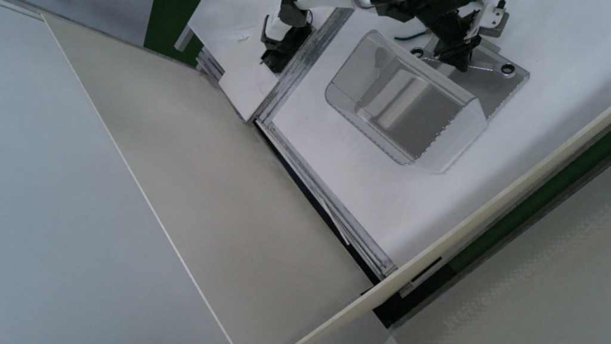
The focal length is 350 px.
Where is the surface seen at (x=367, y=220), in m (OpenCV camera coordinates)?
(0.181, 0.143, 1.019)

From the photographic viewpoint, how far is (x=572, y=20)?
2.598 ft

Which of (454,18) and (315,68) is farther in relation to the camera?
(315,68)

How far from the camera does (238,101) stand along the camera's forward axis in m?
1.300

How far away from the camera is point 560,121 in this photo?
79.3 centimetres

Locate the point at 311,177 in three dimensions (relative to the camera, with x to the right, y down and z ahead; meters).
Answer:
(0.019, 0.019, 1.154)

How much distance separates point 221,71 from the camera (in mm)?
1362

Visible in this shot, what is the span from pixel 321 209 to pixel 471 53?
2.658 ft

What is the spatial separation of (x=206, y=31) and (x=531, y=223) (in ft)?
4.281

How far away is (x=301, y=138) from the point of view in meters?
1.152

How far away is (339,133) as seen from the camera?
42.53 inches

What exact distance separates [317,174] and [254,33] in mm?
580

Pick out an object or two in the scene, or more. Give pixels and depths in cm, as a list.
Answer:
- large silver ratchet wrench (499,70): 76.4 cm

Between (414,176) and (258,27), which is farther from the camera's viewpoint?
(258,27)

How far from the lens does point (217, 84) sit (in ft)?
4.489

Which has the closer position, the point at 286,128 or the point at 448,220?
the point at 448,220

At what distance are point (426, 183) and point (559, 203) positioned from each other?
0.297 m

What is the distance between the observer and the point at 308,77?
1.151 m
